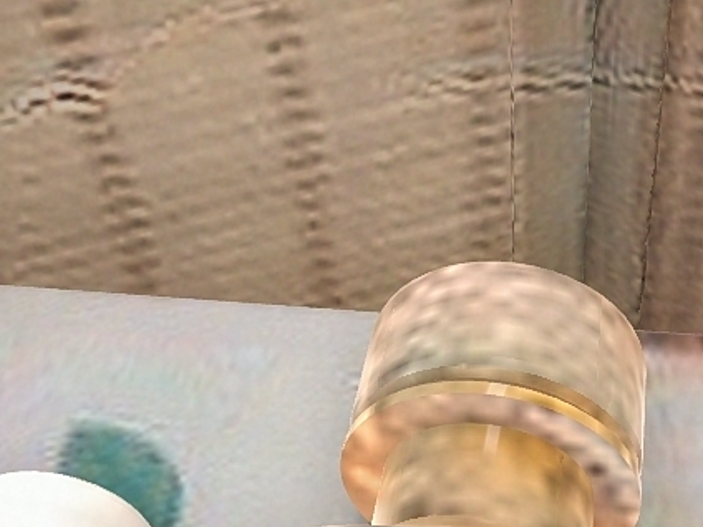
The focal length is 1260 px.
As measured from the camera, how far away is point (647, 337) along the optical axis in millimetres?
227

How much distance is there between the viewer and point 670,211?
18.72 inches

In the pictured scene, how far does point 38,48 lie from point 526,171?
18.3 cm

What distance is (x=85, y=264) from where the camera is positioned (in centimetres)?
45.4

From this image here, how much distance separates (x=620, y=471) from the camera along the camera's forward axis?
165 mm

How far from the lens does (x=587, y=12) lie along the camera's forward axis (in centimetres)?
42.8

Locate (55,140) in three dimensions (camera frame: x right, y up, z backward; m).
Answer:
(-0.097, 0.041, -0.415)

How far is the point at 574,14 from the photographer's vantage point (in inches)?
16.82

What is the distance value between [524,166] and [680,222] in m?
0.064

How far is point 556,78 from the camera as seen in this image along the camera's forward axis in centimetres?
44.4

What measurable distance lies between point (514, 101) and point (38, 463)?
0.268 m

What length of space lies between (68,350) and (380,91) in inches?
8.53

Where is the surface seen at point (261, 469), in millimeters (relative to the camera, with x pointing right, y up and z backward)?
(-15, -35, -215)

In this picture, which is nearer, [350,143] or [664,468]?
[664,468]

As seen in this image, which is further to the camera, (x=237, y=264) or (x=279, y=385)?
(x=237, y=264)

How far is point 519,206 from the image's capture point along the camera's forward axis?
481mm

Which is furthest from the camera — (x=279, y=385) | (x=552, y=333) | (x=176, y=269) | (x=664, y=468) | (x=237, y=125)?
(x=176, y=269)

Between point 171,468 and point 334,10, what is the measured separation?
0.736ft

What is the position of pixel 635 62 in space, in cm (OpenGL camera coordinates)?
(9.9, 7.0, -43.7)

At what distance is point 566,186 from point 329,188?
3.65 inches

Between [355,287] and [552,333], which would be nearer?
[552,333]

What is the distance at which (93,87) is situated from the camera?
40.5cm

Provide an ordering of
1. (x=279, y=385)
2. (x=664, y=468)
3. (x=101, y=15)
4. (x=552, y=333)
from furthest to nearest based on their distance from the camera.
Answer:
(x=101, y=15) > (x=279, y=385) > (x=664, y=468) > (x=552, y=333)
